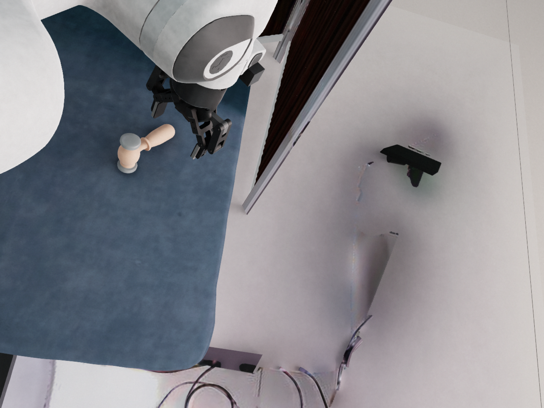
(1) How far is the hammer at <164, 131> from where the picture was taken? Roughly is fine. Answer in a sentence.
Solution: The depth is 80 cm.
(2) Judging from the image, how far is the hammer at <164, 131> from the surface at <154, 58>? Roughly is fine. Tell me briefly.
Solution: Around 35 cm, point to point.
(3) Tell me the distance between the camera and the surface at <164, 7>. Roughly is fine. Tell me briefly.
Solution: 42 cm.
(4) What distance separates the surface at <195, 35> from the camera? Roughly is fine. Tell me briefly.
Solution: Close to 43 cm.
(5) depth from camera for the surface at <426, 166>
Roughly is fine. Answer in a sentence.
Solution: Its depth is about 171 cm.
